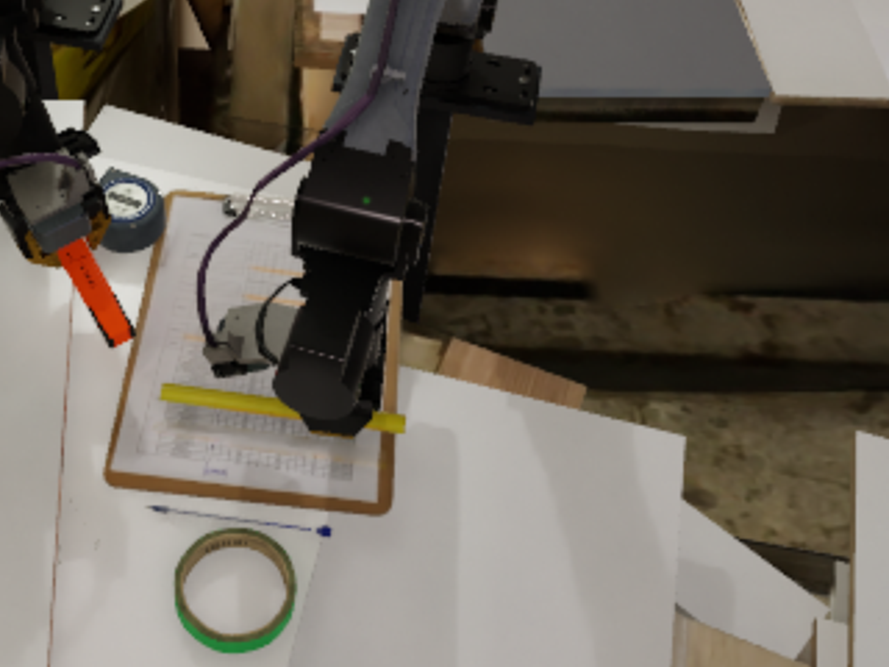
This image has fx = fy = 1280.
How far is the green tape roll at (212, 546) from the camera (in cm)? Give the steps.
True size ≈ 9.1 cm
Edge pixels: (236, 528), (236, 652)
Size in the image = 652 - 528 = 124 px
Distance from the camera = focal length × true size / size in the image = 1280 × 9.1 / 124 = 93.9 cm
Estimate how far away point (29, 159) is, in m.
0.923
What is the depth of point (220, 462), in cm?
102.1
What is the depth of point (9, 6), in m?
0.969
